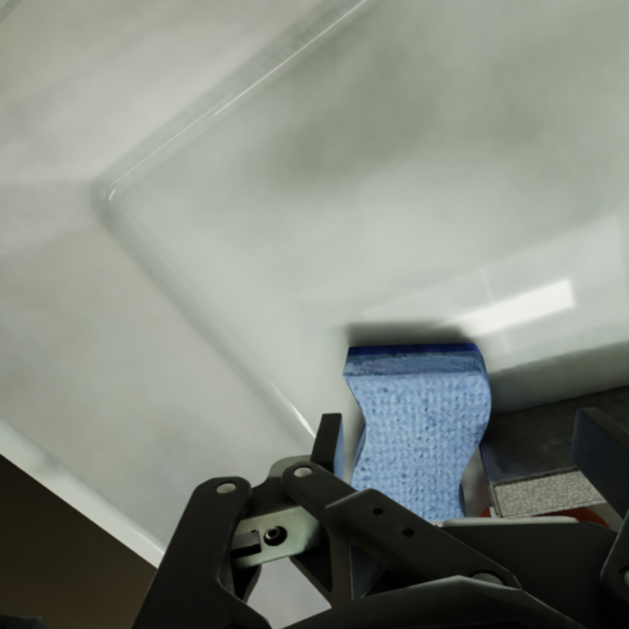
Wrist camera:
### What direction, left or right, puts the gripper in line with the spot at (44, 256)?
left

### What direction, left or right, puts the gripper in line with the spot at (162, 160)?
left

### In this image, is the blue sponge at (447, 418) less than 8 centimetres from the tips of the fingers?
yes

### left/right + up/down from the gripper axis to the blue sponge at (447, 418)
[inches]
0.2 inches to the right; 0.6 inches down

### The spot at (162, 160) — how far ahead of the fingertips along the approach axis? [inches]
1.5 inches

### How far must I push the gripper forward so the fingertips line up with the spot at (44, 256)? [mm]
5 millimetres

